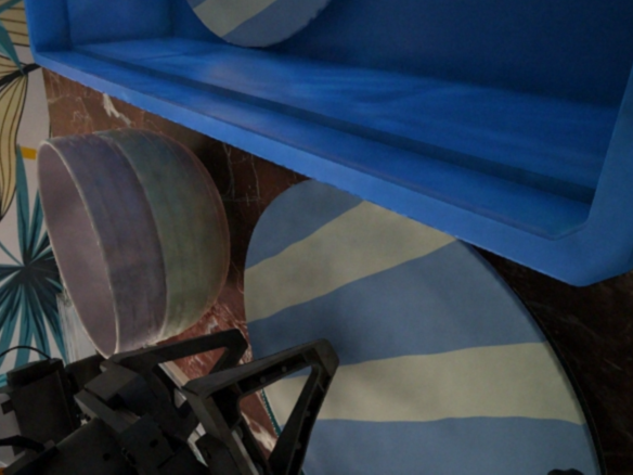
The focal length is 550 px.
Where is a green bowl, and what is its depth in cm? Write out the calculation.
Pixel: (193, 286)
Edge pixels: (148, 129), (197, 322)
Apparent span = √((197 - 148)² + (322 - 129)²) = 199 px
True span ≈ 13.2 cm
Distance from the camera = focal length × true span / apparent span = 550 × 13.2 / 199 = 36.5 cm
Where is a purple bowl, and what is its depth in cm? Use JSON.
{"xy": [120, 256], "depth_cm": 30.9}
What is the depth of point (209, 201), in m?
0.351
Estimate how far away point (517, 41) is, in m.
0.193
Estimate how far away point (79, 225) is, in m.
0.442
